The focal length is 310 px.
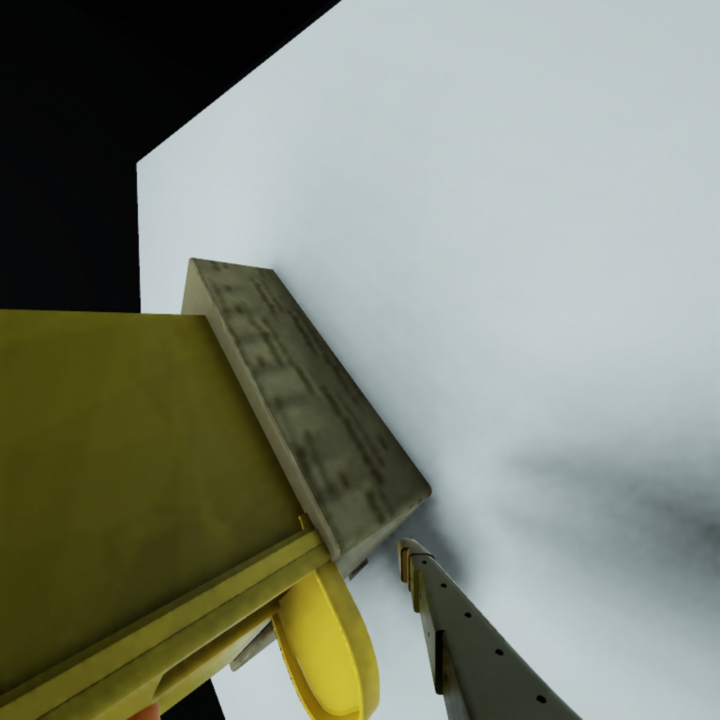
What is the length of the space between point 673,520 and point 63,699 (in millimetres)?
190

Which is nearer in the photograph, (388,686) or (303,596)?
(303,596)

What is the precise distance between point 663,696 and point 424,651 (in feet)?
0.399

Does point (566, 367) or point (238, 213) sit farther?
point (238, 213)

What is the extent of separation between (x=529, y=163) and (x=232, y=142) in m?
0.328

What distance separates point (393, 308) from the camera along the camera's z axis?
0.190m

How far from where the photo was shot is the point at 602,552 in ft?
0.403

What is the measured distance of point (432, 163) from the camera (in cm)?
16.4

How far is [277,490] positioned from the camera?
147 millimetres

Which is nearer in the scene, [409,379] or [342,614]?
[342,614]

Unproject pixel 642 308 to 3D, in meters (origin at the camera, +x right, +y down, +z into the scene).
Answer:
(0.101, -0.018, 0.109)

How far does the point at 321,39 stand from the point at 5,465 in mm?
307

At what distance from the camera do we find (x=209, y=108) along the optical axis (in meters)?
0.370

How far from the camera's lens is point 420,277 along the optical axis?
0.175m

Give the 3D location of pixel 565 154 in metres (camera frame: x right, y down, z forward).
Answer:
(0.082, -0.082, 0.122)

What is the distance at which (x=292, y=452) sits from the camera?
15.2cm

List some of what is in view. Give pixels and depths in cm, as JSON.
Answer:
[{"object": "rectangular block", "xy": [317, 411], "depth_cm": 18.1}]

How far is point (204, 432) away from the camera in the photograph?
0.153 meters
